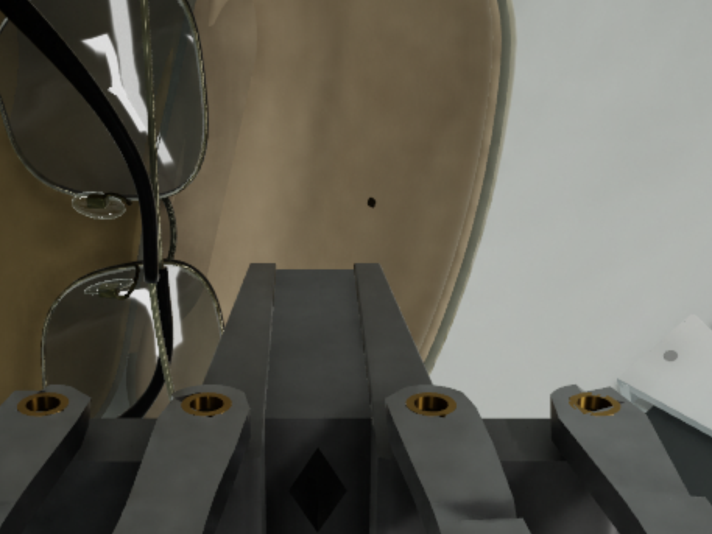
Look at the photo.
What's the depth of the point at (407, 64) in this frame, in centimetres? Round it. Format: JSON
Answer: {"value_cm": 26}
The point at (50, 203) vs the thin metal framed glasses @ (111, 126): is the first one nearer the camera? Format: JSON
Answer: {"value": false}
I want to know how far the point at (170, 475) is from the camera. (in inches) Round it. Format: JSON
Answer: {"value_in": 4}
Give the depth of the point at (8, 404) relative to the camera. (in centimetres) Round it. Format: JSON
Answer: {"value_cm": 12}
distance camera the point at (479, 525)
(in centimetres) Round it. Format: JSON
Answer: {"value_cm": 10}
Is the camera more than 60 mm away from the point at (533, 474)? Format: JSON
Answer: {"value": true}
